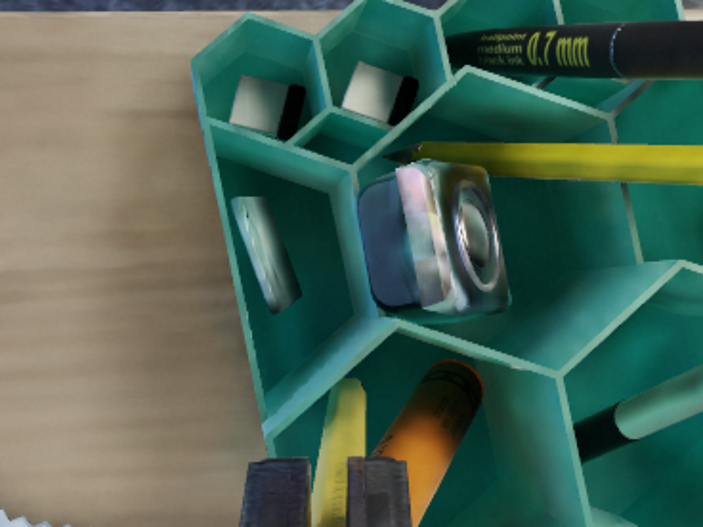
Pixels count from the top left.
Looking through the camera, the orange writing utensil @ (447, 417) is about 29 cm away.
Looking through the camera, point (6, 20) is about 32 cm away.
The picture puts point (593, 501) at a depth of 32 cm.
